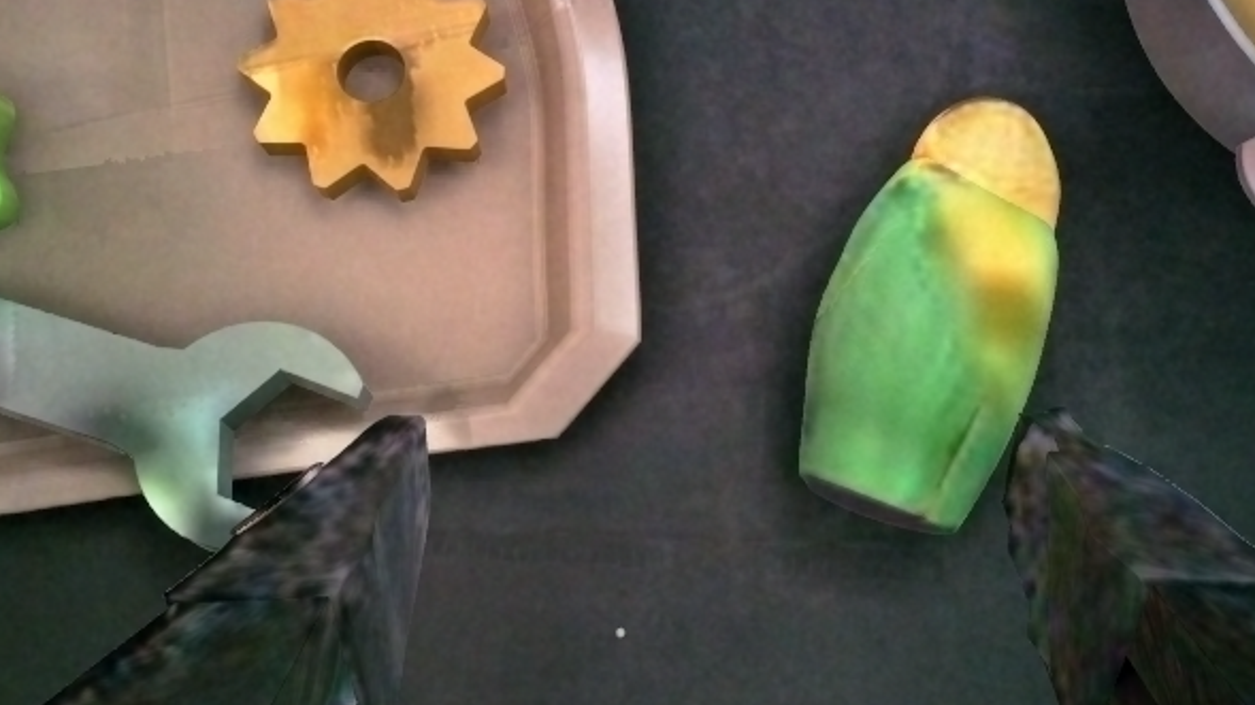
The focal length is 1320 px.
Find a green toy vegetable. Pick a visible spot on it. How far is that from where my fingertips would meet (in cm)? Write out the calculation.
Where the fingertips would meet: at (700, 429), depth ≈ 12.7 cm
Green toy vegetable: at (898, 314), depth ≈ 23.6 cm
Forward = object depth - fingertip depth = 23.6 - 12.7 = 10.9 cm
Right of the fingertips ≈ 4.0 cm
Down from the fingertips ≈ -0.8 cm
Distance = √(forward² + right² + down²) = √(10.9² + 4.0² + (-0.8)²) = 11.6 cm
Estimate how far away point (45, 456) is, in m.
0.252
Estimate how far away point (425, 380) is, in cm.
26.1
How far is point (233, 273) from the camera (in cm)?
26.5
